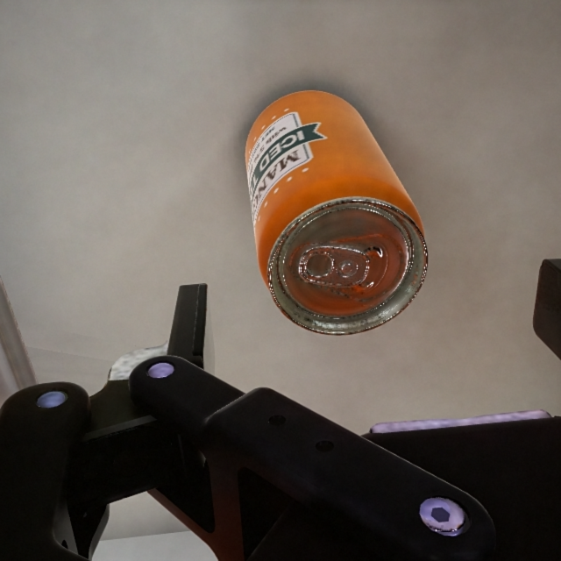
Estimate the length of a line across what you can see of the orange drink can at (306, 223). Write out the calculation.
Physical size ≈ 5.2 cm
Endpoints: (256, 249), (398, 177)
Apparent size = √((398 - 256)² + (249 - 177)²) = 159 px
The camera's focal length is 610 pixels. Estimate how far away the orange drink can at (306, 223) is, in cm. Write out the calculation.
Depth = focal length · physical size / apparent size = 610 · 5.2 / 159 = 19.9 cm
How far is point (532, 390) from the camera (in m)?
0.390
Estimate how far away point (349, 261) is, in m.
0.198
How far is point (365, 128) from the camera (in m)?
0.245
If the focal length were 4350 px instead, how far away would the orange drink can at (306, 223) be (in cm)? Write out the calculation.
Depth = focal length · physical size / apparent size = 4350 · 5.2 / 159 = 142.3 cm
